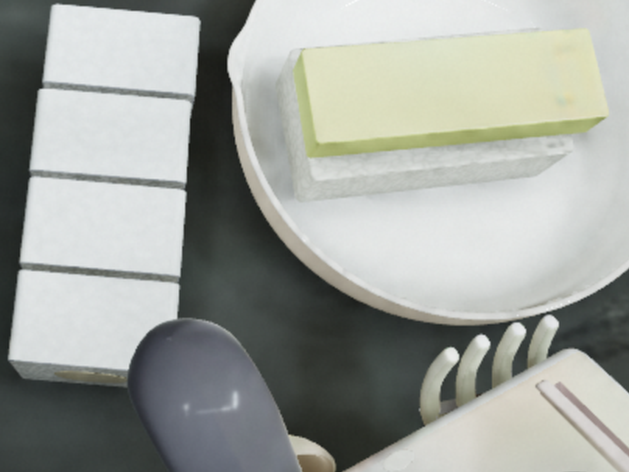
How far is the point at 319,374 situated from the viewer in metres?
0.26

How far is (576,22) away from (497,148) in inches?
2.17

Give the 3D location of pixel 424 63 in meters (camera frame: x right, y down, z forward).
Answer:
(0.026, -0.043, 0.244)

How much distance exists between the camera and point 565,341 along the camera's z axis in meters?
0.27

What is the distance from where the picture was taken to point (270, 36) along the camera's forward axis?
0.27 metres

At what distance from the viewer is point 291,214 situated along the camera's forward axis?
261mm

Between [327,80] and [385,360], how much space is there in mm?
77

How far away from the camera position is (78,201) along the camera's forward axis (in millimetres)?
216

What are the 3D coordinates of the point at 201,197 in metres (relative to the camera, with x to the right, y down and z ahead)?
(-0.032, -0.011, 0.262)

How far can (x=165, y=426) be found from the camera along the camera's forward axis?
0.313ft

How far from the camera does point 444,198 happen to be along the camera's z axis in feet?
0.90

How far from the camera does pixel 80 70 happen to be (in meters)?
0.23
